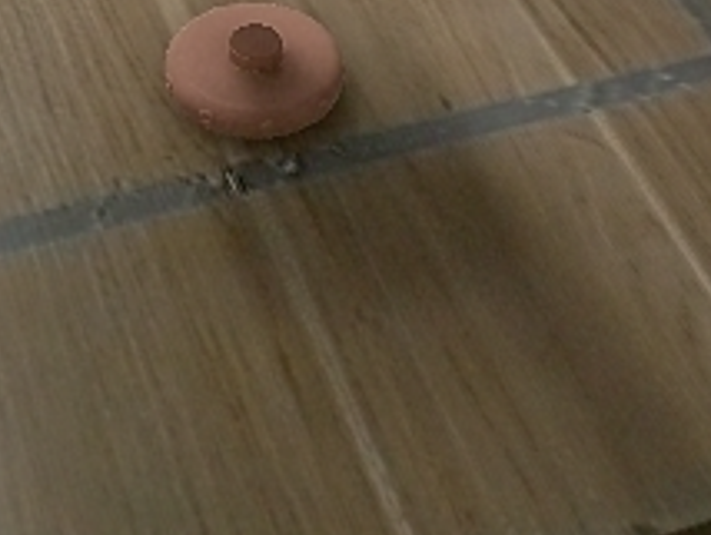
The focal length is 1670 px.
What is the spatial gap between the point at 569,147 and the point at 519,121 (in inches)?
1.10

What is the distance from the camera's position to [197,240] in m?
0.734

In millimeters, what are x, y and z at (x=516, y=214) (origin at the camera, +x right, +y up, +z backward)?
(73, 24, -756)

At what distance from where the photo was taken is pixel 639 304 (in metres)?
0.726

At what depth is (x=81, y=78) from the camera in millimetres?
798

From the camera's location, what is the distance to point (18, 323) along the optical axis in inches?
27.49

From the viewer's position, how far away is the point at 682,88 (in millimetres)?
819

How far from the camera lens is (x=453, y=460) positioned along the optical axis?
2.188 feet

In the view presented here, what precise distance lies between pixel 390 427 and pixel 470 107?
0.192 meters

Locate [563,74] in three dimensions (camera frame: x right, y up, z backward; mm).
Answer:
(103, 95, -820)

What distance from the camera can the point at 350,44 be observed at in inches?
32.49

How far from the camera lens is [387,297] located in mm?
720

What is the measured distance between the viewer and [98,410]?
26.47 inches

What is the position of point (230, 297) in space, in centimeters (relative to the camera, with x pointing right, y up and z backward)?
(-5.3, -1.2, -71.4)
